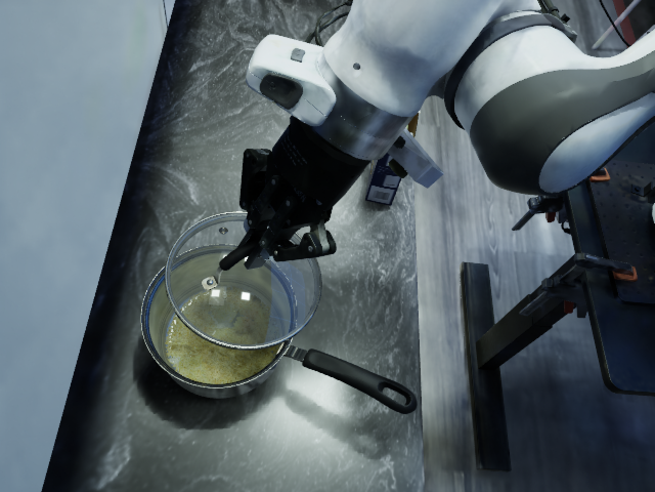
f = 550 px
The silver pot at pixel (357, 376) is more remote from the camera than the spot at pixel (47, 213) by 40.3 cm.
The segment joining the silver pot at pixel (357, 376) and the spot at pixel (298, 98) has a length of 31.3 cm.
Along the camera's viewing axis, the spot at pixel (298, 98) is 40.7 cm out.
The distance from the camera to the spot at pixel (436, 367) is 165.4 cm.
